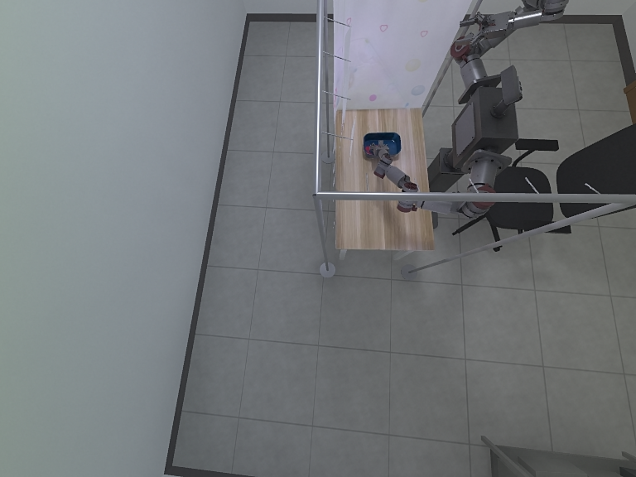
Of the point at (363, 176) and the point at (209, 233), is the latter farther from the camera? True or false?
=> true
Does the point at (340, 238) appear deeper in the image than the point at (468, 140)? True or false?
=> true
how far between the point at (363, 176) and the point at (209, 233)
[feet] Round it.
=> 5
Now find how far the point at (340, 238) is from the point at (468, 140). [feet] Round it.
=> 3
Range to the point at (368, 168)? [feet] Round it.
=> 6
Tell me how far into the scene the point at (435, 170) sits, measured from the camera. [feet] Round it.
=> 5
Let me know the depth of the point at (417, 119). [feet] Round it.
=> 6
